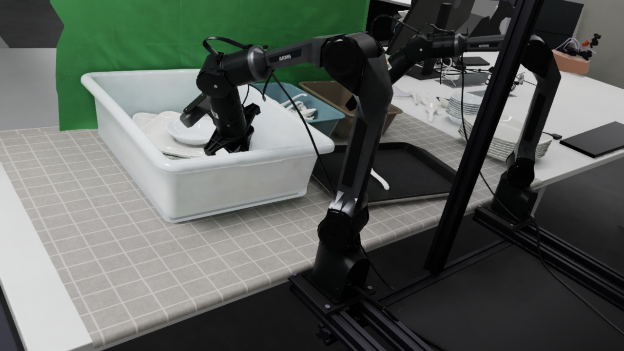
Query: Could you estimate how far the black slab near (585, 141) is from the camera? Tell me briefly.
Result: Estimated at 1.9 meters.
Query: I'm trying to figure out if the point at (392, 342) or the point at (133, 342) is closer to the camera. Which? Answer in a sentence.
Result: The point at (392, 342) is closest.
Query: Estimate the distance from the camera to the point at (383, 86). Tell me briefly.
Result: About 0.7 meters.
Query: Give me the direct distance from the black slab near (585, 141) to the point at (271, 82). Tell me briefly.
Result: Estimated: 1.2 meters.
